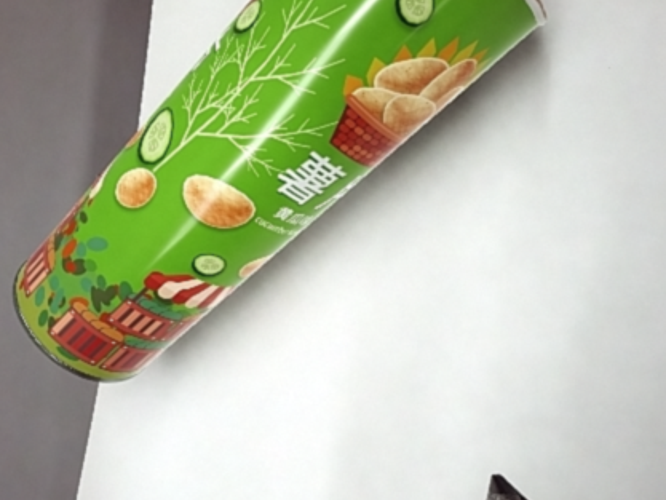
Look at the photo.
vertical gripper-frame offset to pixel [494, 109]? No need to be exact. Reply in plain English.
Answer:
That's 3 cm up, gripper frame.
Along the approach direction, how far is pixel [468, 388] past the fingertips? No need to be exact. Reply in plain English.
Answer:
10 cm ahead.
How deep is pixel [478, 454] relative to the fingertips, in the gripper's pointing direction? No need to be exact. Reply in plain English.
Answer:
About 9 cm.
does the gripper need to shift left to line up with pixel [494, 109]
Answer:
No
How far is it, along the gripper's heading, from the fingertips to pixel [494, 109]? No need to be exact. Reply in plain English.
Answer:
Approx. 15 cm.
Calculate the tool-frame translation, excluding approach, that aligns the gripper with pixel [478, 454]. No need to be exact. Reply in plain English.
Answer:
The in-plane displacement from the gripper axis to pixel [478, 454] amounts to 8 cm right and 7 cm down.
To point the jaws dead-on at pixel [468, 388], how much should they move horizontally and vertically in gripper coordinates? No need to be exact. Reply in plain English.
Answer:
The gripper should go 7 cm right and 5 cm down.
